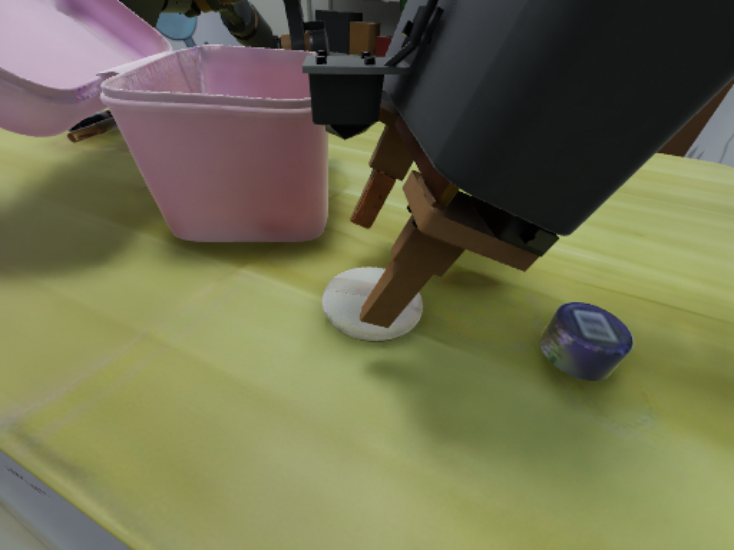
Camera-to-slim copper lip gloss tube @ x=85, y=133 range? 358 millimeters
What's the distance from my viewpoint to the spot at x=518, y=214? 77 millimeters
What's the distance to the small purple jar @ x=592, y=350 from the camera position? 146 millimeters
